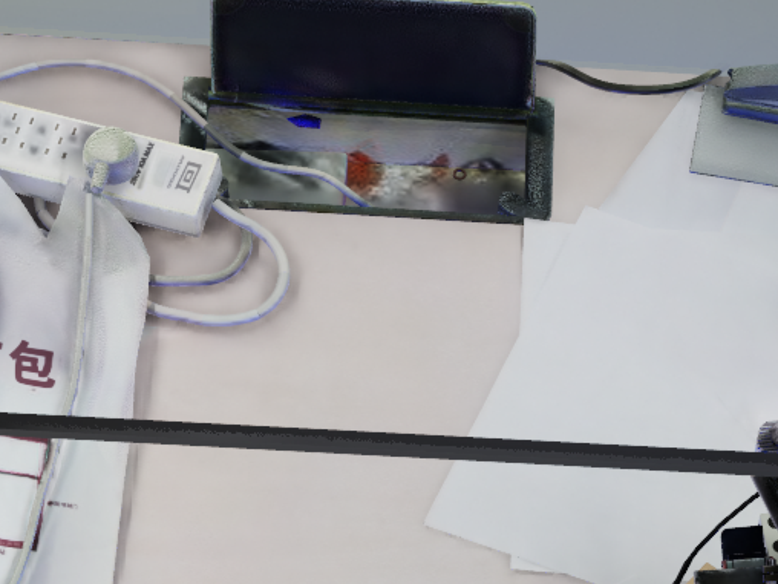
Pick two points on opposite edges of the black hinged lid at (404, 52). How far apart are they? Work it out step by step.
Actual size ≈ 23.2 cm
Edges: (210, 41), (535, 61)
Size in the image = sqrt((535 - 210)^2 + (61 - 41)^2) = 326 px
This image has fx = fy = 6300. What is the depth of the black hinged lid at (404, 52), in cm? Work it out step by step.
Depth = focal length * actual size / size in the image = 6300 * 23.2 / 326 = 448.3 cm
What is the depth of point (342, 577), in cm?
427.8
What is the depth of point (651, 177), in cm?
447.7
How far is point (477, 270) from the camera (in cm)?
443.1
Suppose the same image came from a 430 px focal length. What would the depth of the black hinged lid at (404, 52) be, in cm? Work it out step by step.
Depth = focal length * actual size / size in the image = 430 * 23.2 / 326 = 30.6 cm
